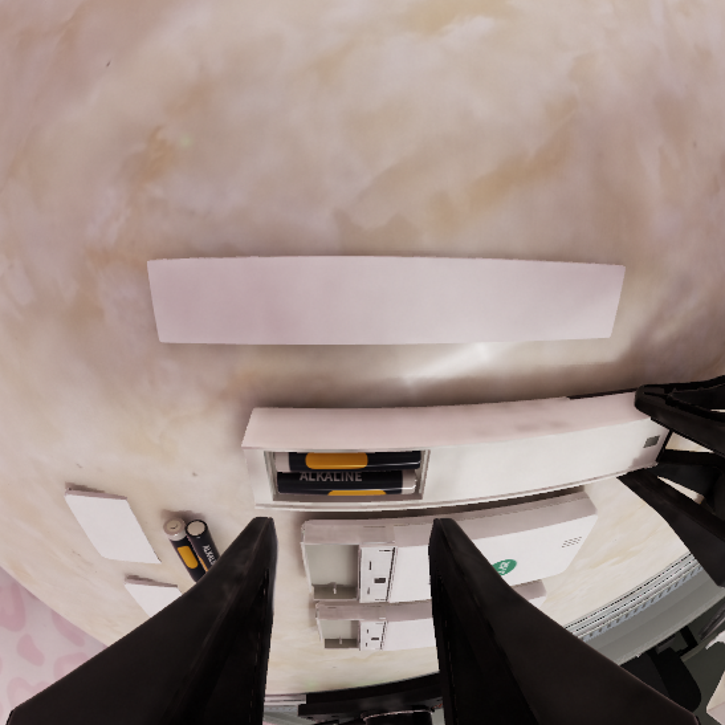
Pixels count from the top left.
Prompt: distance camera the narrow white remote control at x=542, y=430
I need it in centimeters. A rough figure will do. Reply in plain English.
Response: I'd estimate 11 cm.

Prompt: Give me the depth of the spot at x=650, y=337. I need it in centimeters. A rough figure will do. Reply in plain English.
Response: Maybe 12 cm.

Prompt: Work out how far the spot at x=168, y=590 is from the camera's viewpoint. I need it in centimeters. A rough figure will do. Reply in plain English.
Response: Close to 18 cm.

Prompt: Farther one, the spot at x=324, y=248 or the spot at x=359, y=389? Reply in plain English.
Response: The spot at x=359, y=389.

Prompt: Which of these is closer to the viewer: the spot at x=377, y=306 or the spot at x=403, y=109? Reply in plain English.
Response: The spot at x=403, y=109, by the look of it.

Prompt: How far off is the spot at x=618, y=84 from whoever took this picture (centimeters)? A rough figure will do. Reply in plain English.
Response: Around 8 cm.

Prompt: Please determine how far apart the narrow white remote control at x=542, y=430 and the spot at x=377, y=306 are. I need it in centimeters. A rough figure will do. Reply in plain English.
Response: 6 cm

